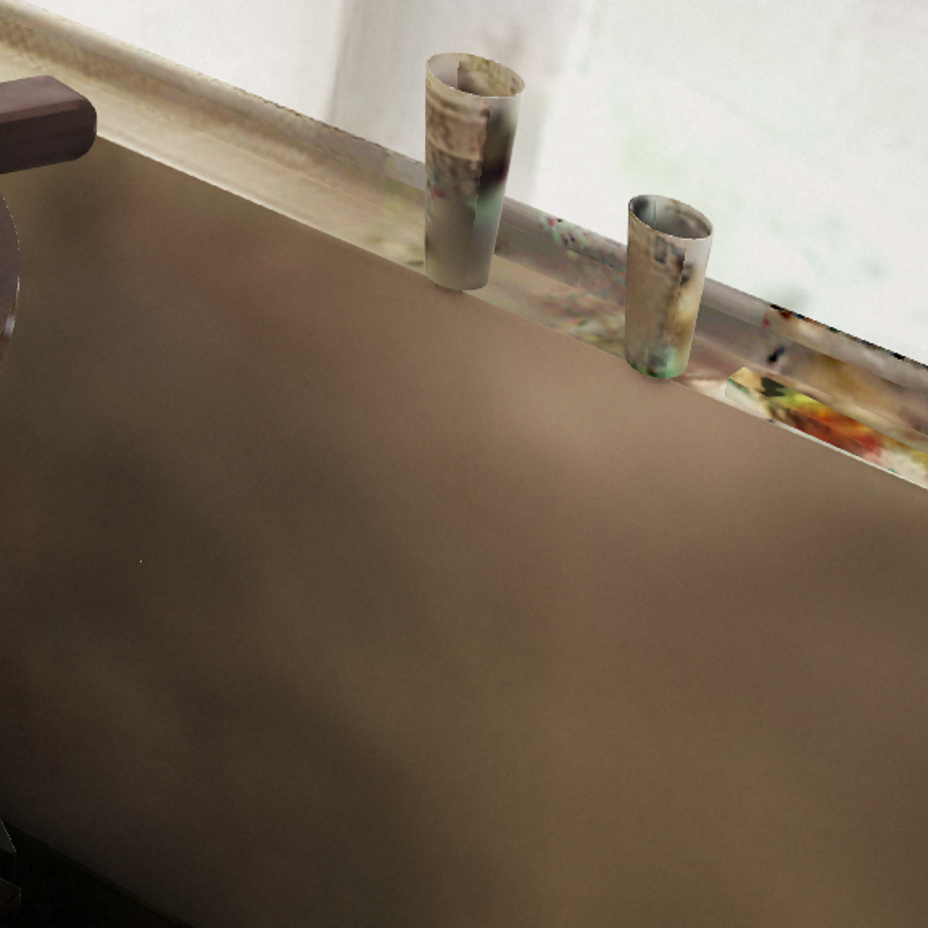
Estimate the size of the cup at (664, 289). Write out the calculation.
True size ≈ 13.4 cm
Edges: (658, 376), (672, 198)
Size in the image = √((672 - 658)² + (376 - 198)²) = 179 px
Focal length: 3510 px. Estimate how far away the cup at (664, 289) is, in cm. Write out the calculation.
Distance = focal length × true size / size in the image = 3510 × 13.4 / 179 = 262.8 cm
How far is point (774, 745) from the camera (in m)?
2.707
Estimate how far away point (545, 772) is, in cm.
286.9
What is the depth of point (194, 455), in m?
2.986
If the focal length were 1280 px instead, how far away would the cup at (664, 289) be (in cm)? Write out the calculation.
Distance = focal length × true size / size in the image = 1280 × 13.4 / 179 = 95.8 cm
